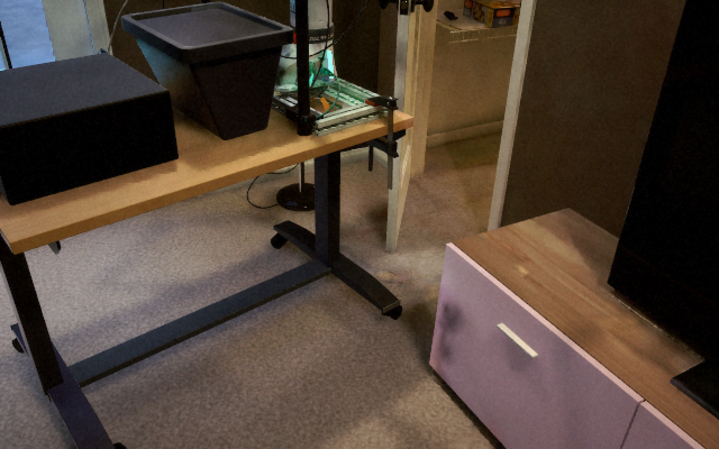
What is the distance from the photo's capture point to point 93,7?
7.063ft

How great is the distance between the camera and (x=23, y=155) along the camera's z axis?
3.894 ft

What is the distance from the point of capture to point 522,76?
202.4cm

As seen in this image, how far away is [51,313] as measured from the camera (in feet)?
6.622

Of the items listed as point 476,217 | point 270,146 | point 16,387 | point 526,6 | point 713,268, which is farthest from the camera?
point 476,217

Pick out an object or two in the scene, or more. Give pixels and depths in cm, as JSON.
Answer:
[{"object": "floor lamp", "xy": [290, 200], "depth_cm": 260.8}]

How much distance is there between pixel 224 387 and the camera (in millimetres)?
1765

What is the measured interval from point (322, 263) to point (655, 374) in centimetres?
114.3

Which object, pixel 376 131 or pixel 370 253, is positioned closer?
pixel 376 131

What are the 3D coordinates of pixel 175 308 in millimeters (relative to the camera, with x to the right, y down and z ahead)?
(-596, 272, 2056)

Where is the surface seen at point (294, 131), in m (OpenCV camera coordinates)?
(-0.158, -0.227, 1.553)

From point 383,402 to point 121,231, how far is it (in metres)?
1.293

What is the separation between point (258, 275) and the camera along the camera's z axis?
87.29 inches

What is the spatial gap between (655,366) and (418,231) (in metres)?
1.330

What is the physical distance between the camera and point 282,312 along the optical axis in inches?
80.63

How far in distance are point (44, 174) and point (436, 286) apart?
133.4 centimetres

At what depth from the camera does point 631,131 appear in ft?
5.614
